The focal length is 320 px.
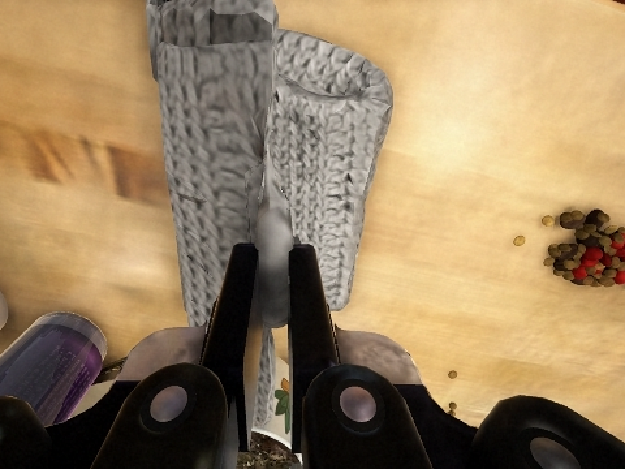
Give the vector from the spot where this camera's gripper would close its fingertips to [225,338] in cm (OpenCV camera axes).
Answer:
(-0.3, 0.6, -3.4)

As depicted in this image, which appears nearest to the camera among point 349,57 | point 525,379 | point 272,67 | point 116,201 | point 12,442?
point 12,442

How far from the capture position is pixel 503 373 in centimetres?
22.3

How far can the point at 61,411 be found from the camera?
0.145 metres

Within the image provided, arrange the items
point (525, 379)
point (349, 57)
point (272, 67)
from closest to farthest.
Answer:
point (272, 67) < point (349, 57) < point (525, 379)

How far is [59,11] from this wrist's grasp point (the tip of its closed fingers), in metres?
0.142

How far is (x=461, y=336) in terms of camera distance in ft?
0.680

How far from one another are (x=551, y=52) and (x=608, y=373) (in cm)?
21.1

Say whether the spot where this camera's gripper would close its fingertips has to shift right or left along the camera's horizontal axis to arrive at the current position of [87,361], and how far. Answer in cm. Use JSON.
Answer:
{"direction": "left", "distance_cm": 11.6}

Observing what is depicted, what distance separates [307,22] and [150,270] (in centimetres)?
14.5

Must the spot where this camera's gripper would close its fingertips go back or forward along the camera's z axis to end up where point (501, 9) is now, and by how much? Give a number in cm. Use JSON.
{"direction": "forward", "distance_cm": 5.5}

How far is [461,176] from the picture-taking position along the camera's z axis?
0.164m

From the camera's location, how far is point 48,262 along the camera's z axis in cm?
16.3

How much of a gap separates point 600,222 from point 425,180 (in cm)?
9.2

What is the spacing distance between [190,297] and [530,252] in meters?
0.179

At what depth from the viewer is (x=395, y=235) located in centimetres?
17.4

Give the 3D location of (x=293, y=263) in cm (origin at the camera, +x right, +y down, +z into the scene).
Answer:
(-0.4, 0.6, 6.6)

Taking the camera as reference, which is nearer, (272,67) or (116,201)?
(272,67)

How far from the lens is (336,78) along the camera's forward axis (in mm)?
135

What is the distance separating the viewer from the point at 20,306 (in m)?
0.173

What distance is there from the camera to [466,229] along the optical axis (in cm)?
17.6

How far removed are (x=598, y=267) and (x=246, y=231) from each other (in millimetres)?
195

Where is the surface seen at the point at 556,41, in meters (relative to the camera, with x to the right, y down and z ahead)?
(0.101, -0.081, 0.143)

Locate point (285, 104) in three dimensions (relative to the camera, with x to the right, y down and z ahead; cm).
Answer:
(-1.2, -5.5, 13.5)

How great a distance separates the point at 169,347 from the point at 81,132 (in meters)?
0.141

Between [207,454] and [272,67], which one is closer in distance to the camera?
[207,454]
